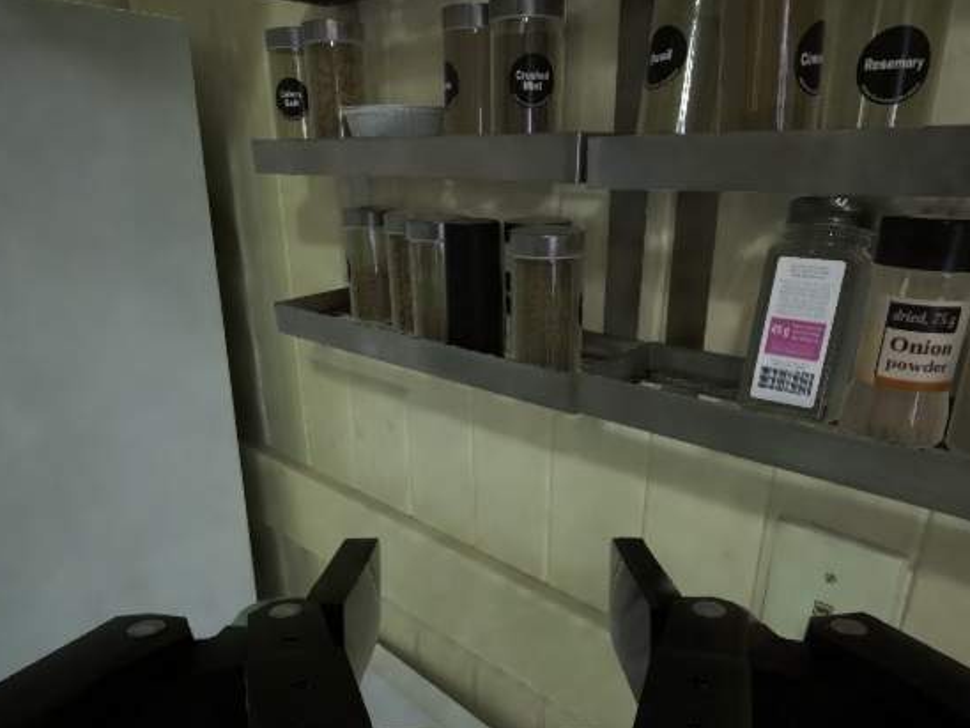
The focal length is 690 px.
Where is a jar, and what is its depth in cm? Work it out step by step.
Pixel: (514, 91)
Endpoints: (490, 76), (561, 76)
Apparent span = 561 − 490 = 71 px
Actual span ≈ 4.2 cm
Depth = focal length × actual span / apparent span = 690 × 4.2 / 71 = 40.8 cm
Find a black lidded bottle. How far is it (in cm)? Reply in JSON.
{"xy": [903, 381], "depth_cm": 31.4}
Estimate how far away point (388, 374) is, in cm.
64.5
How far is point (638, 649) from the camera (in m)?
0.123
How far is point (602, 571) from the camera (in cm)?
53.6
